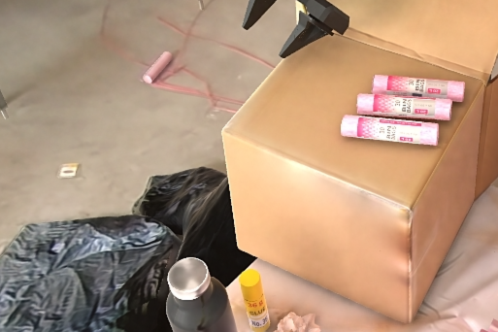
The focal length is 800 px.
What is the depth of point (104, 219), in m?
1.91
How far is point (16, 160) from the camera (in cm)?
210.9
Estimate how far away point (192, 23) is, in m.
2.51
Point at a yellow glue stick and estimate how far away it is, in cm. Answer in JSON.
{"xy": [260, 324], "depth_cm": 111.0}
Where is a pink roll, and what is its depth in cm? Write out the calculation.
Pixel: (411, 132)
Endpoints: (340, 124), (438, 134)
Size in the image = sqrt((438 - 340)**2 + (134 - 124)**2) = 99 px
Actual size ~ 12.4 cm
Distance = focal length * actual size / size in the image = 800 * 12.4 / 99 = 100.2 cm
